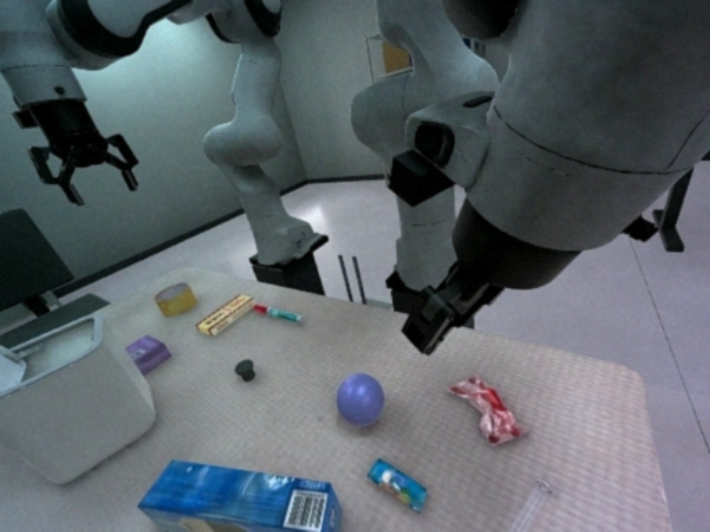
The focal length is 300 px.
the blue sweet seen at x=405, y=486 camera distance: 32 centimeters
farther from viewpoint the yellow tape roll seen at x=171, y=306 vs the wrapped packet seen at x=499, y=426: the yellow tape roll
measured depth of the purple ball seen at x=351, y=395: 37 centimeters
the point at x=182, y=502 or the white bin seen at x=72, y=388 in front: the point at x=182, y=502
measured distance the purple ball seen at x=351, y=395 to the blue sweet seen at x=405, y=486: 11 centimeters
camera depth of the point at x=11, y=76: 45 centimeters
